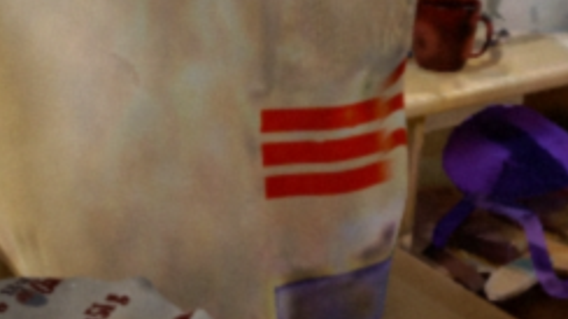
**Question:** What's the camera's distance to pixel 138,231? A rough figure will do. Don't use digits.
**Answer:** forty-five centimetres

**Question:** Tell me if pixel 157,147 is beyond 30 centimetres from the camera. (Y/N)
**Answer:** Y

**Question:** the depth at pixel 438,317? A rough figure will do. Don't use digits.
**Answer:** fifty-four centimetres

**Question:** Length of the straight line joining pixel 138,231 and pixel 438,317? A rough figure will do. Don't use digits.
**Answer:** sixteen centimetres

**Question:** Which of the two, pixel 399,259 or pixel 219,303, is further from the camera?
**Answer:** pixel 399,259

